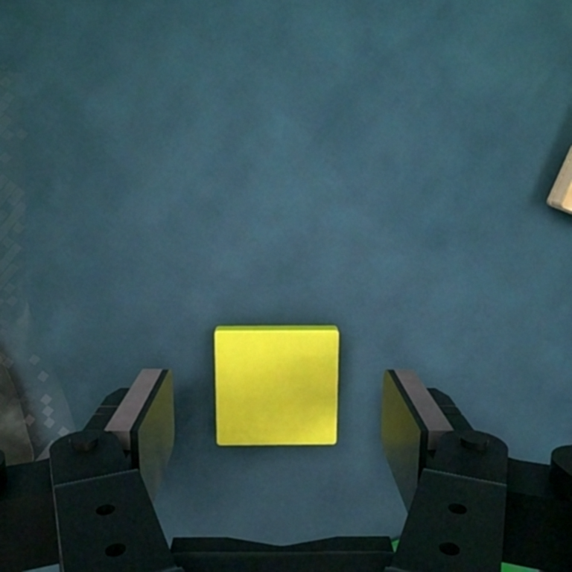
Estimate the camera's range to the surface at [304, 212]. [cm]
I'd say 16.8cm.
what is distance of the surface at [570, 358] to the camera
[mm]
Approximately 180mm.
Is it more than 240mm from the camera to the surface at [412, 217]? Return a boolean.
False
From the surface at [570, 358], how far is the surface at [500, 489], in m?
About 0.109m, straight-line.
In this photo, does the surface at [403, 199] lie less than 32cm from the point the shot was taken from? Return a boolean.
True
